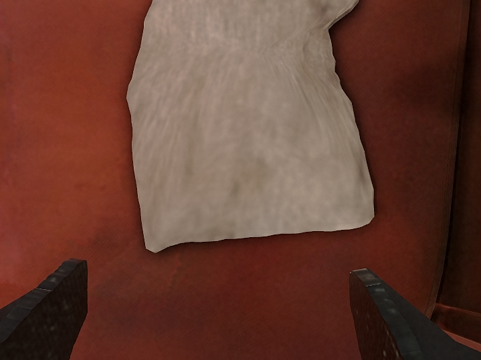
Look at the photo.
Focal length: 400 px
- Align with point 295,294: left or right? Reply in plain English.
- Right, that's it.
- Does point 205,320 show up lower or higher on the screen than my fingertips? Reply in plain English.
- Point 205,320 is lower in the picture.
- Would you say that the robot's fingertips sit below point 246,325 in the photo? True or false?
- False.
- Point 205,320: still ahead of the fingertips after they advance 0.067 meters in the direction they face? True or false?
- True.
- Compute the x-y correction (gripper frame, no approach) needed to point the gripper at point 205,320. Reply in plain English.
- Go 0.022 meters left and 0.108 meters down.
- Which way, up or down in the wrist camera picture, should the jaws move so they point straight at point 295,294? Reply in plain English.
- Nudge it down.
